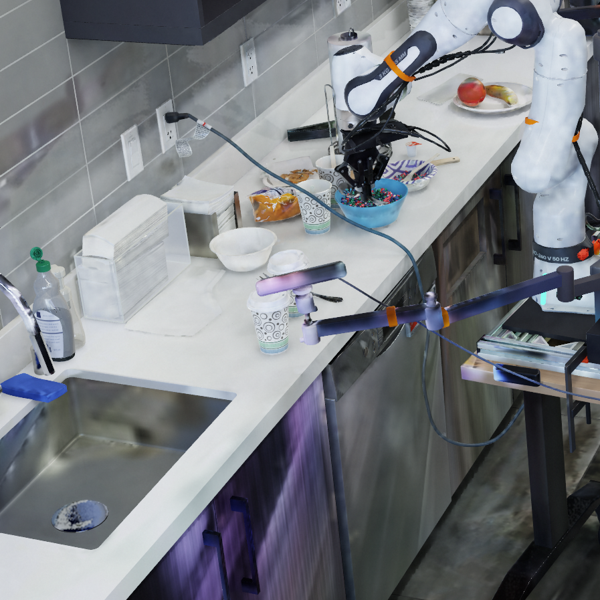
Would you mind estimating how wide the white bowl at pixel [237, 249] is?
A) 0.14 metres B) 0.07 metres
=> A
